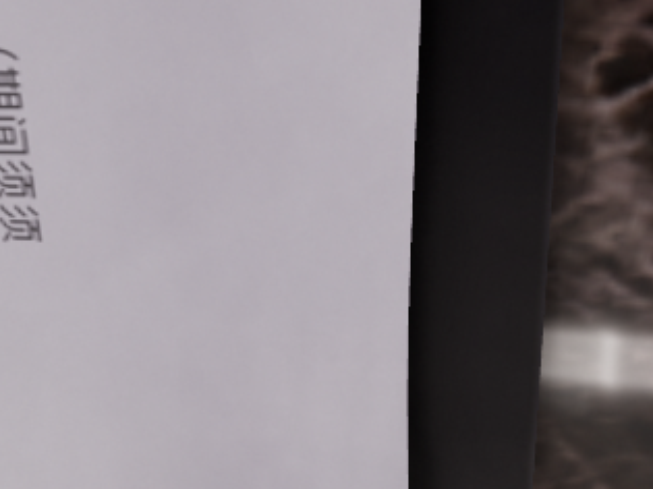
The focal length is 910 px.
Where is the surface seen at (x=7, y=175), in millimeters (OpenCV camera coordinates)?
(-26, -6, 73)

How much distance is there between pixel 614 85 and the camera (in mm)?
73

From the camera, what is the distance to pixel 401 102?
69 millimetres

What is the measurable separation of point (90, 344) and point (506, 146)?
0.129 feet

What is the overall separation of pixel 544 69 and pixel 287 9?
20 millimetres

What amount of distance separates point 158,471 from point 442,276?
0.03 meters

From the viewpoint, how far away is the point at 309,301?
0.08m

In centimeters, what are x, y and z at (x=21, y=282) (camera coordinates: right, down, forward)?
(-2.6, 0.3, 7.7)

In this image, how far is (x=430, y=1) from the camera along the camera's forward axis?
6.8cm

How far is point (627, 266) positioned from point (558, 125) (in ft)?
0.05

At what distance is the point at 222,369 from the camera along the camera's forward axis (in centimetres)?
8.0

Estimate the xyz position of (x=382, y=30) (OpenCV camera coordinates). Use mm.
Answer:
(4, -16, 67)

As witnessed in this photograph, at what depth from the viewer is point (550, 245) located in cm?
8.0

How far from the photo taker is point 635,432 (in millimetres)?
88

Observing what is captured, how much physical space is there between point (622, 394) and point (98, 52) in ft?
0.18

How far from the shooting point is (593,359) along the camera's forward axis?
85 millimetres

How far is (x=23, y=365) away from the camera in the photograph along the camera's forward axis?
8.1cm
